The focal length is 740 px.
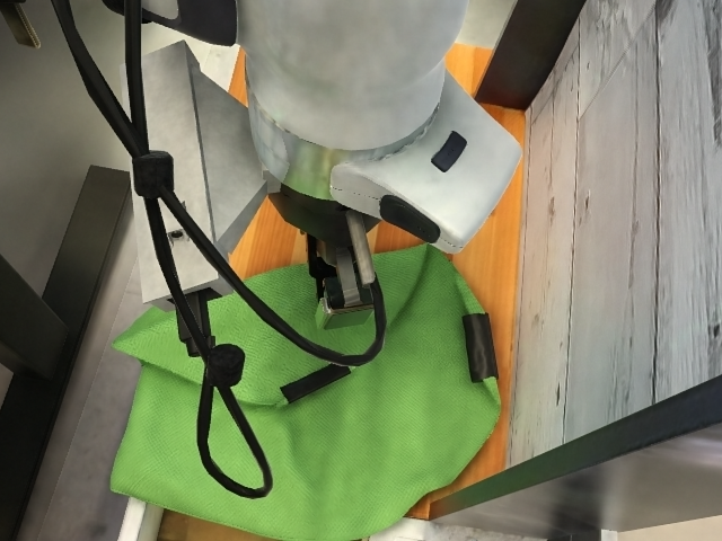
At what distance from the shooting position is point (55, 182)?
119.9cm

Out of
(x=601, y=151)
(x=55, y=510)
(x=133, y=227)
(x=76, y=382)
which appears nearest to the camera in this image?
(x=601, y=151)

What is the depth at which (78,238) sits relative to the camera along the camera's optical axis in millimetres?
1128

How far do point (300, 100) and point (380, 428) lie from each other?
0.275 m

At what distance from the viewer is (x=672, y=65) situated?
13.29 inches

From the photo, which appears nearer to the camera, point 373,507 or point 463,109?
point 463,109

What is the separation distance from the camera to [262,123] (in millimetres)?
325

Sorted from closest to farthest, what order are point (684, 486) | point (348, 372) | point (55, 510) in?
point (684, 486) < point (348, 372) < point (55, 510)

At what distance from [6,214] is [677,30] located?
108.5 cm

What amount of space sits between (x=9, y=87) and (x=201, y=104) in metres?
1.055

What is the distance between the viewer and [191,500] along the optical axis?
479mm

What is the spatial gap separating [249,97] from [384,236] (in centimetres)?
25.3

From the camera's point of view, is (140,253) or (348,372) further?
(348,372)

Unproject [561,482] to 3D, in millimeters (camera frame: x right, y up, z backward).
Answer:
(77, -82, -284)

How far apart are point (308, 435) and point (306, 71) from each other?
0.293m

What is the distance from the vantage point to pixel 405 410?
510mm

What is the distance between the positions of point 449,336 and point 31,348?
640mm

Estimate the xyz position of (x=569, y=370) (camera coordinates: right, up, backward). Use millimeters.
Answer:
(115, -55, -407)

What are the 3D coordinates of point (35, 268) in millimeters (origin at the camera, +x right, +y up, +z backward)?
(-491, 3, -1139)

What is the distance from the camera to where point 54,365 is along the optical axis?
3.416ft

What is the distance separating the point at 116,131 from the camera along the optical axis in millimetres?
244

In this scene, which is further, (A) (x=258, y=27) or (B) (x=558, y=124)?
(B) (x=558, y=124)

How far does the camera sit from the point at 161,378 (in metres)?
0.507
